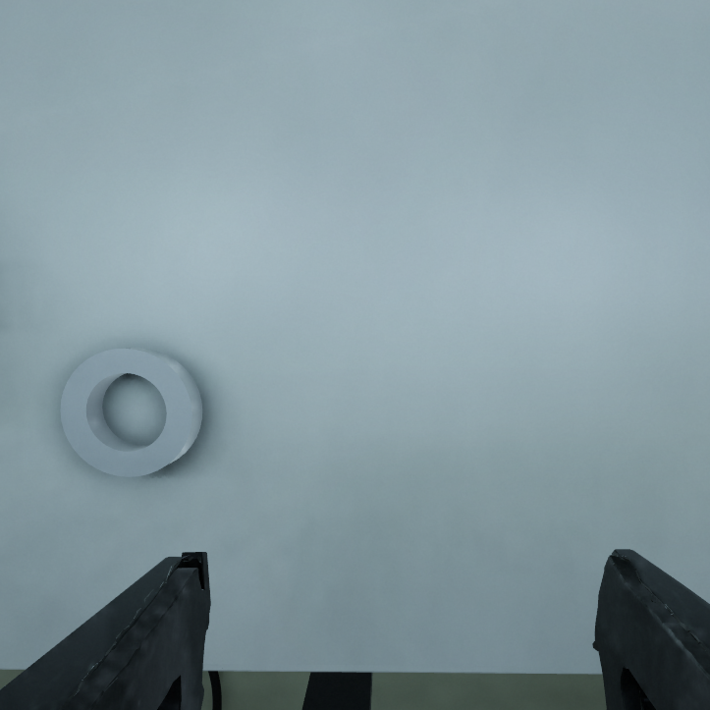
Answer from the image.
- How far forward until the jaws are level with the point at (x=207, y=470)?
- 0.243 metres
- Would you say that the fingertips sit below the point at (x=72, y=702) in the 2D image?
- no
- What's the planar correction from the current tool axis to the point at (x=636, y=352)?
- 0.133 metres to the right, then 0.107 metres down
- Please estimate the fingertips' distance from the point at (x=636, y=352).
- 0.322 metres
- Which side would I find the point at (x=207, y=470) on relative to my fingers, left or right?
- left
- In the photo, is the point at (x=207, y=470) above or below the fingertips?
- above
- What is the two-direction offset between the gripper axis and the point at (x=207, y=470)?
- 0.101 metres to the left, then 0.160 metres down
